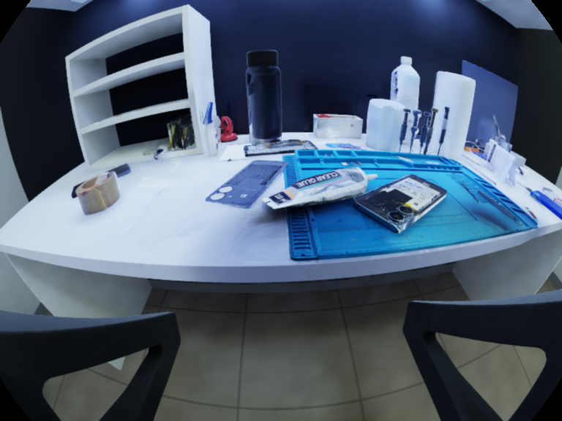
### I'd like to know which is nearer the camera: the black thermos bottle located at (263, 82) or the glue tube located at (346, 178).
glue tube

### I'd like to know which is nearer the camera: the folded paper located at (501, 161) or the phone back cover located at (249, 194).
phone back cover

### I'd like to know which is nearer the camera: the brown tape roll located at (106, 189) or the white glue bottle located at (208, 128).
brown tape roll

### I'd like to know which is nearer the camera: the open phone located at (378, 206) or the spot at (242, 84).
open phone located at (378, 206)

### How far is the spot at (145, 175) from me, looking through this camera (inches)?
16.5

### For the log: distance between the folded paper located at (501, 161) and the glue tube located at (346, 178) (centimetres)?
50.6

